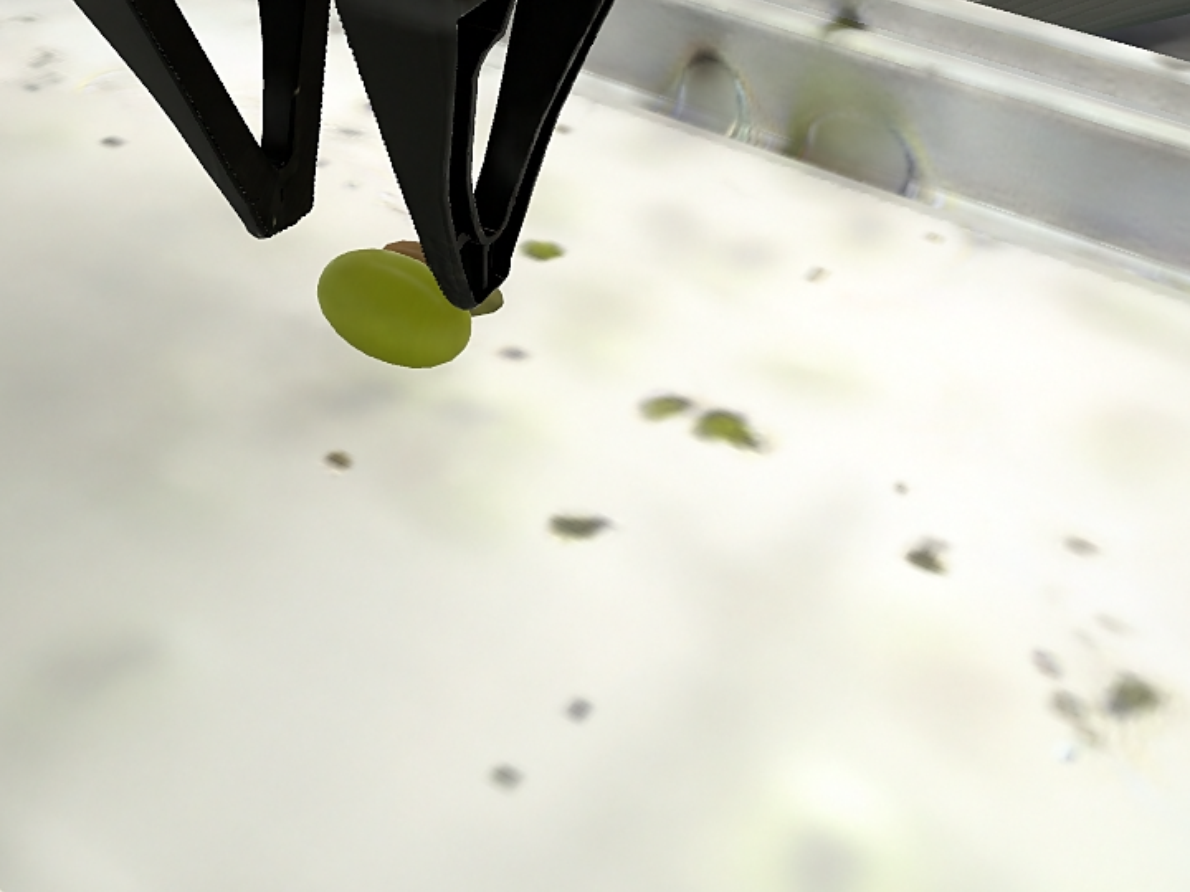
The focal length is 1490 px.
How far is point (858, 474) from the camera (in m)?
0.26
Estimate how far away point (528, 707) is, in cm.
21.7
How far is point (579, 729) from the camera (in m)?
0.21
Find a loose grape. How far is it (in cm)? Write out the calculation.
Position in the image: (428, 329)
Edge pixels: (338, 256), (446, 363)
Size in the image = √((446 − 338)² + (363 − 256)²) = 152 px
True size ≈ 2.9 cm
Depth = focal length × true size ÷ size in the image = 1490 × 2.9 ÷ 152 = 28.4 cm
